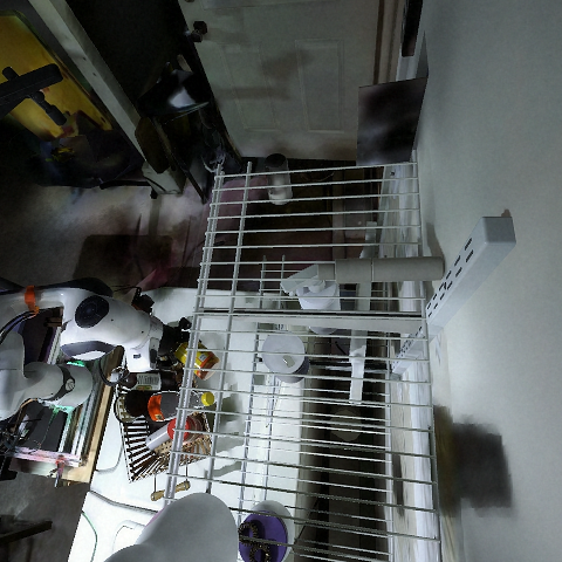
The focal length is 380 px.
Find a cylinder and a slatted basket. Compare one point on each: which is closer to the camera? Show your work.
Cylinder: at (425, 267), depth ~ 45.0 cm
Slatted basket: at (155, 471), depth ~ 105.3 cm
Depths: 45.0 < 105.3
Closer: cylinder
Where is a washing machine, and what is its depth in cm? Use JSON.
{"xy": [79, 552], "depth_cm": 114.5}
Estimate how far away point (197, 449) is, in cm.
109.3
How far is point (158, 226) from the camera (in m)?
2.61
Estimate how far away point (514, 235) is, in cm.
26.1
